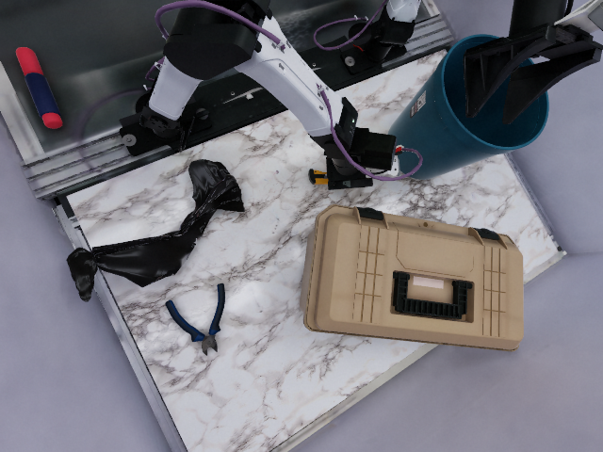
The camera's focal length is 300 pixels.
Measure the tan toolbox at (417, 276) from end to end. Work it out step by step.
Actual size ≈ 43.6 cm
Endpoints: (304, 265), (523, 288)
Size in the image = √((523 − 304)² + (288 − 265)²) = 220 px
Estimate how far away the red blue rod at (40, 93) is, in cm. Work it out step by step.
Actual size ≈ 18.7 cm
Endpoints: (22, 47), (55, 128)
Size in the image = √((55 − 22)² + (128 − 47)²) = 87 px
Distance from the camera = focal length × actual size ÷ size in the image = 300 × 18.7 ÷ 87 = 64.5 cm
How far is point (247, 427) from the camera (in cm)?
65.1
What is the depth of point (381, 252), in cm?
54.0
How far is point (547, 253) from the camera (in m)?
0.876
